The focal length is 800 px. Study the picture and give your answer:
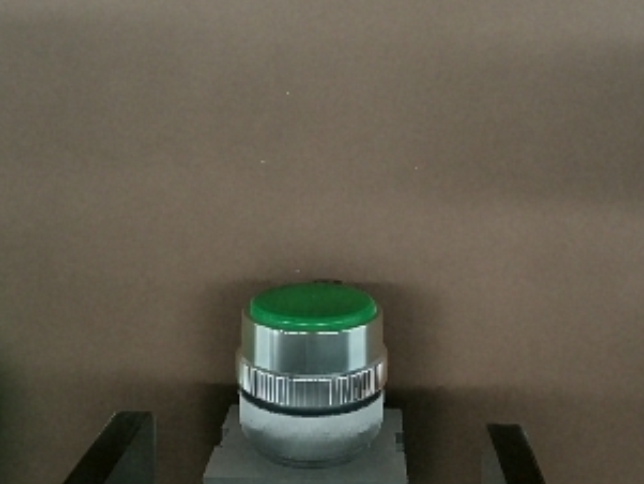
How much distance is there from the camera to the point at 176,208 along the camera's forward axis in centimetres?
16.5

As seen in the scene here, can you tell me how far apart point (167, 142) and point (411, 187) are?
0.051m

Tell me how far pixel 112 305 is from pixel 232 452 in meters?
0.042

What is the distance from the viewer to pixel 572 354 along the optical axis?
6.58 inches

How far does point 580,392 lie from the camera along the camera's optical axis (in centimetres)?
16.9

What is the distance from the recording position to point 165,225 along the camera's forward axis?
166 mm

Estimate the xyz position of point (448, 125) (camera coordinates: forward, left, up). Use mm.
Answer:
(158, -25, 23)

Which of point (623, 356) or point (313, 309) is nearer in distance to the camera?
point (313, 309)

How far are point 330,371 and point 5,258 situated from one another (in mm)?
76

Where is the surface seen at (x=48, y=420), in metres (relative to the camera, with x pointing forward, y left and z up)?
(0.177, 0.060, -0.039)

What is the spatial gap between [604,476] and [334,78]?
10.2cm

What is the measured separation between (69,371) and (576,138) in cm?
11.7

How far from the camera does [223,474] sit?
14.6cm

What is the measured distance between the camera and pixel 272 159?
0.529ft

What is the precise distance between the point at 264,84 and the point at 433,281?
0.053 metres

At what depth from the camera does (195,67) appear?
0.158 meters

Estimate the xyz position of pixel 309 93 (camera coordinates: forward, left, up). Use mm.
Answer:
(158, 3, 30)

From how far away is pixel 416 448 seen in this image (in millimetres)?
174

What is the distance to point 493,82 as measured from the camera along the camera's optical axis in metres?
0.155

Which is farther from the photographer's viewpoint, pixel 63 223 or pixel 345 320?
pixel 63 223
